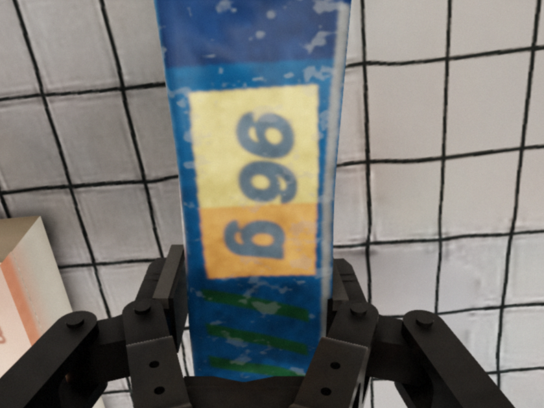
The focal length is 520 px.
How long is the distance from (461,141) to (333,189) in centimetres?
12.8

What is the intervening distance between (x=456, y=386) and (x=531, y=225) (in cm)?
17.0

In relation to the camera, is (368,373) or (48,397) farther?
(368,373)

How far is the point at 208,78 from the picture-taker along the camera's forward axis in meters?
0.133

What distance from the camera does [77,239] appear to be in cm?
27.8

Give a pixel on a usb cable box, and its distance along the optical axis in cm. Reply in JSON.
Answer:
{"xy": [28, 240], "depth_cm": 25.4}

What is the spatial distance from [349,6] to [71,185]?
0.617ft

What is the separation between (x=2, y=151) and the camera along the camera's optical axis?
0.843 ft

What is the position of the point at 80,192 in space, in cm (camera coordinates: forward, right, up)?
(26.6, -9.9, 0.6)

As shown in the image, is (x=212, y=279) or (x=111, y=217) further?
(x=111, y=217)

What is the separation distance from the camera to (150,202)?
0.268 metres

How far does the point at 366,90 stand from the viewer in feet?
0.788

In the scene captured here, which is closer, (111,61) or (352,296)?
(352,296)

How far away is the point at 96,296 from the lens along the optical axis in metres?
0.294

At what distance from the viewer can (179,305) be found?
0.174 m

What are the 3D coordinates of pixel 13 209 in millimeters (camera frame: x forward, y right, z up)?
(271, -136, -3)

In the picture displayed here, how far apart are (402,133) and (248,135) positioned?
12.9 centimetres

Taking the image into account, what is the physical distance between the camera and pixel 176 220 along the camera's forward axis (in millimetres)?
272
